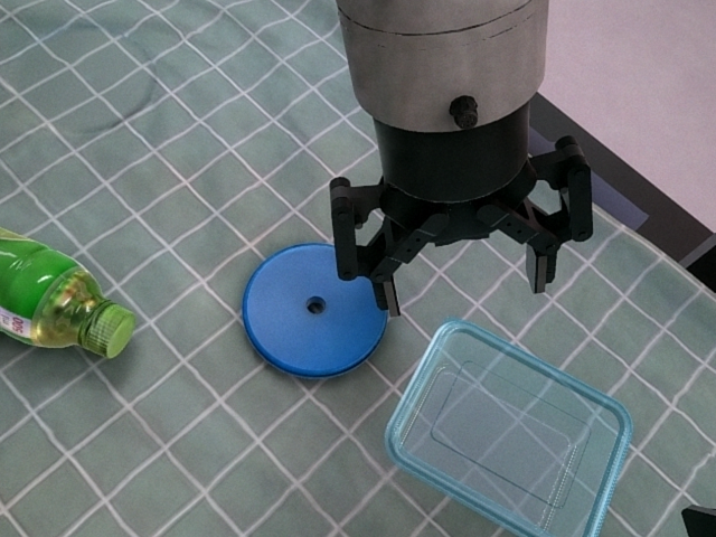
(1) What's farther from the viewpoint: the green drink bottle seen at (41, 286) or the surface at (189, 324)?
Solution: The surface at (189, 324)
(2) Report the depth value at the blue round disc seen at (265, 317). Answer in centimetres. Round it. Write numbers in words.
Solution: Forty-nine centimetres
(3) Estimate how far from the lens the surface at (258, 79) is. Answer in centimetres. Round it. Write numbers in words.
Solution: Fifty-nine centimetres
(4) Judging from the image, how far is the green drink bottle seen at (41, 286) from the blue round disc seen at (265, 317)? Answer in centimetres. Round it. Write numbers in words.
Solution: Fifteen centimetres
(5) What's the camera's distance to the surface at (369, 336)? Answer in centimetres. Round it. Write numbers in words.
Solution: Forty-nine centimetres
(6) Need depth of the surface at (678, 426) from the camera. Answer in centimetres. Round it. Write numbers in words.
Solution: Fifty centimetres
